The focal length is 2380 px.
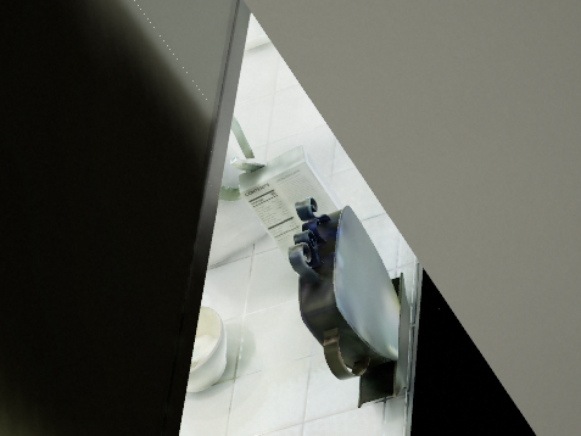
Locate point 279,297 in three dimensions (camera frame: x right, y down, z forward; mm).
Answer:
(-14, 104, 3107)

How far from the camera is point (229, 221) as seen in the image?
3170 millimetres

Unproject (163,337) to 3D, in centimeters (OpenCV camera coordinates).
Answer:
(-12.3, 11.7, 231.4)

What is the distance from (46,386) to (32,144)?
239 mm

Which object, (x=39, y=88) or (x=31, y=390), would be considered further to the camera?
(x=39, y=88)

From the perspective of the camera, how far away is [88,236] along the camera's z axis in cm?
223.4

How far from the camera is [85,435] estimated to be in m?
2.12

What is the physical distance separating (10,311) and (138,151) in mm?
355

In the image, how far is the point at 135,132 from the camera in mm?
2386

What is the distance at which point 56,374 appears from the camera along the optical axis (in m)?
2.11

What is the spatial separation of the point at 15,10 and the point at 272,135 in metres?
1.16

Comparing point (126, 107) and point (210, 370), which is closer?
point (126, 107)

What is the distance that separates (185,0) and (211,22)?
0.183 feet

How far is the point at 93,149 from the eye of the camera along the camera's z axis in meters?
2.29

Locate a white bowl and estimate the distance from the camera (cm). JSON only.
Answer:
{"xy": [214, 362], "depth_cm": 300.9}

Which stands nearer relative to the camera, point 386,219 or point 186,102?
point 186,102

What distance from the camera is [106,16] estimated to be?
2401 millimetres

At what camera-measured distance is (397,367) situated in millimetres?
2858
